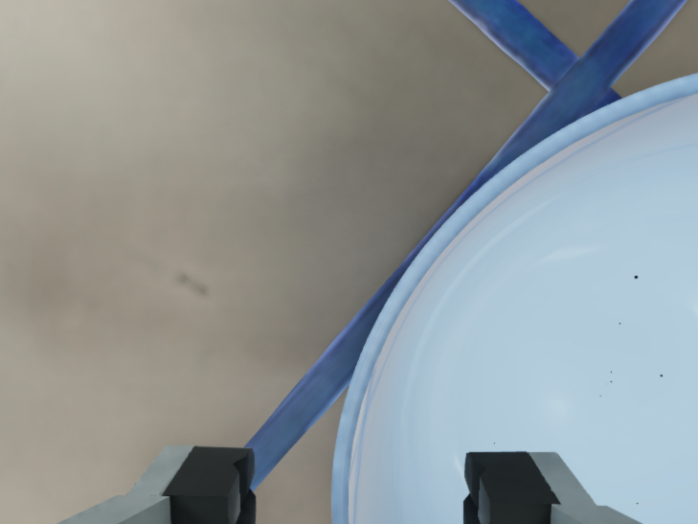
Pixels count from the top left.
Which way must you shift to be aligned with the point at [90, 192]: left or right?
left

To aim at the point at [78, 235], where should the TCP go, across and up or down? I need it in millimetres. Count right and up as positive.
-75, +40

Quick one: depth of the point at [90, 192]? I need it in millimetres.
135

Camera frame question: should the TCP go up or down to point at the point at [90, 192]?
up

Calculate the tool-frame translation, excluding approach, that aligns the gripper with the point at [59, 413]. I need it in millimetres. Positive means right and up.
-84, -11

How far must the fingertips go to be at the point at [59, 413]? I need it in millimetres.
98

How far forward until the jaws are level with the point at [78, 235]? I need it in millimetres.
49

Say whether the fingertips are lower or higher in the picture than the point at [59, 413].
lower

